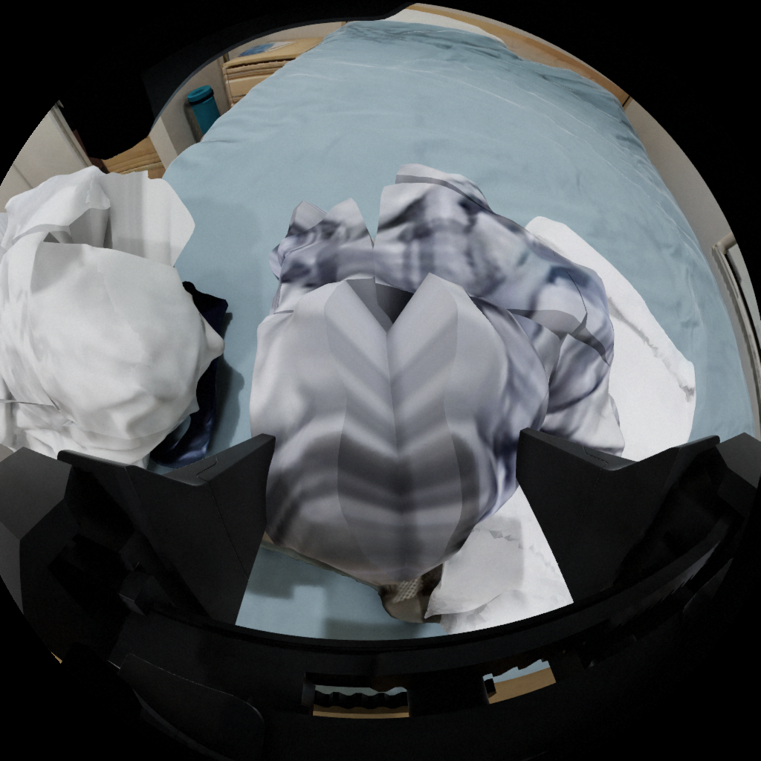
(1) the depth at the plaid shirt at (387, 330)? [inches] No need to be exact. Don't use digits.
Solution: five inches
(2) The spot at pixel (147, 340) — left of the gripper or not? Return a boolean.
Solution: true
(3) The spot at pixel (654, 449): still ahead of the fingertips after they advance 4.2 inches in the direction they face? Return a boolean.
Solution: false
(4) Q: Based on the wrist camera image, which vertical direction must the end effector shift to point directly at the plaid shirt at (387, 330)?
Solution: up
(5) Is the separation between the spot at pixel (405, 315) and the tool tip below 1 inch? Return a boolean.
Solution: false
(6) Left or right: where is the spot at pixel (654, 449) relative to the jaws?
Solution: right
